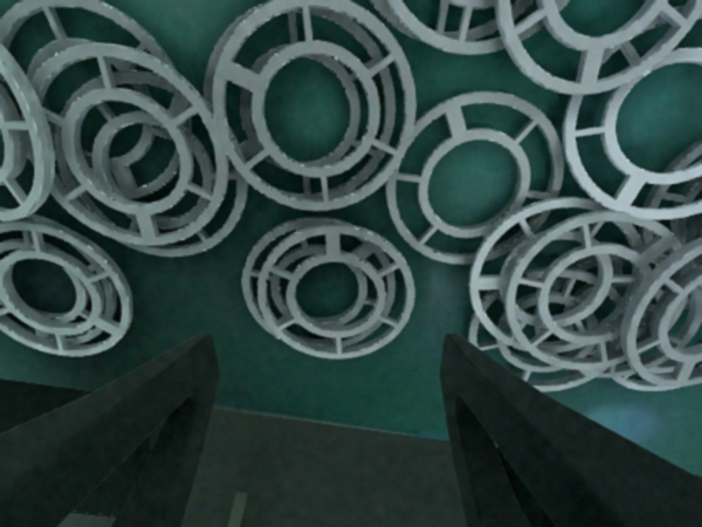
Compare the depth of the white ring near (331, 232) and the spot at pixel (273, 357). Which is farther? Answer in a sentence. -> Of the white ring near (331, 232) and the spot at pixel (273, 357), the more distant from the viewpoint is the spot at pixel (273, 357).
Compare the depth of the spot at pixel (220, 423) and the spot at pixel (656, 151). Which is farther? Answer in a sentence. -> Of the spot at pixel (220, 423) and the spot at pixel (656, 151), the more distant from the viewpoint is the spot at pixel (220, 423).
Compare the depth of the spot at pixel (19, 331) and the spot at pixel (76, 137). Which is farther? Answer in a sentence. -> Of the spot at pixel (19, 331) and the spot at pixel (76, 137), the more distant from the viewpoint is the spot at pixel (19, 331).
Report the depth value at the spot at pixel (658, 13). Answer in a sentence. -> Relative to the camera, the spot at pixel (658, 13) sits at a depth of 9.0 cm.
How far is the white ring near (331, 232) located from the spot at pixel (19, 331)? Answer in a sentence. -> In the real scene, the white ring near (331, 232) and the spot at pixel (19, 331) are separated by 11.8 cm, point to point.
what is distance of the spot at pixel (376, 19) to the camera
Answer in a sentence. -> Judging by eye, the spot at pixel (376, 19) is 9.3 cm from the camera.
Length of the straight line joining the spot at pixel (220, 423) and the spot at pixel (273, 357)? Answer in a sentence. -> Measured in 3D, the distance from the spot at pixel (220, 423) to the spot at pixel (273, 357) is 124.6 cm.
